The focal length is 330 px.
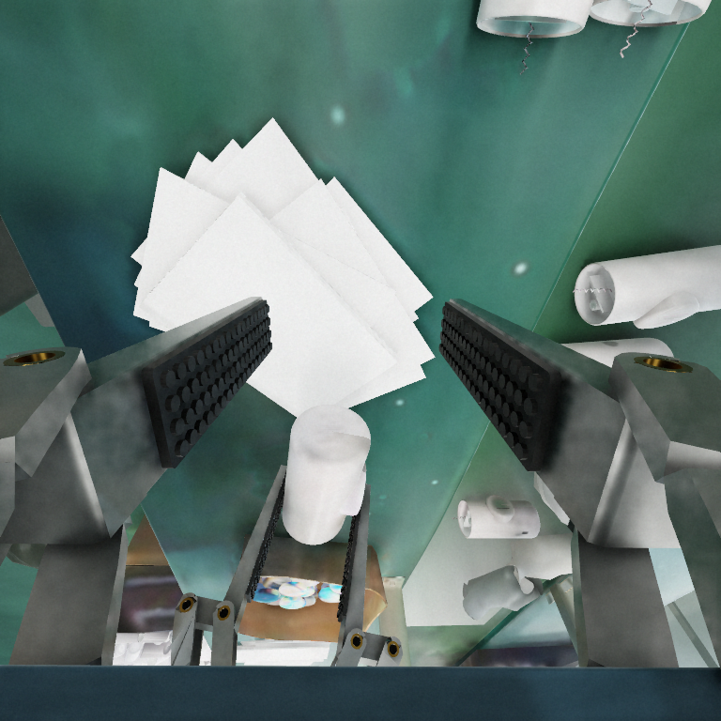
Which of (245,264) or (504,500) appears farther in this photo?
(504,500)

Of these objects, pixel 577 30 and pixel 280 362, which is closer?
pixel 577 30

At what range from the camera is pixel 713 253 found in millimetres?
222

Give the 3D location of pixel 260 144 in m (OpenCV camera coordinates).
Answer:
(-0.054, -0.116, 0.177)

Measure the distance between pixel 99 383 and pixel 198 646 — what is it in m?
0.195

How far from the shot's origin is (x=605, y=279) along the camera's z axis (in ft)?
0.794

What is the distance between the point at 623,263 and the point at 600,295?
0.96 inches

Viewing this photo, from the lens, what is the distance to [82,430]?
0.043 metres

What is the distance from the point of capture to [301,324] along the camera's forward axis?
0.748ft

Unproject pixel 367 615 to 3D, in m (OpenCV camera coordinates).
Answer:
(0.010, 0.374, 0.486)

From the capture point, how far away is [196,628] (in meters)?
0.174

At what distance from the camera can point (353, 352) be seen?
0.245 metres

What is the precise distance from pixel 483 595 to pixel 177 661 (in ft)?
1.887

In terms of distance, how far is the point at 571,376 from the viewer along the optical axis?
5.3cm

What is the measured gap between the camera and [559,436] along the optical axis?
0.056 metres

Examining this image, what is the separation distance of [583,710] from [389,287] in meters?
0.219

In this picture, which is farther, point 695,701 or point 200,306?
point 200,306

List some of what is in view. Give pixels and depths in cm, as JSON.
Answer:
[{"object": "white tube", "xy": [621, 297], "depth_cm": 22.0}]
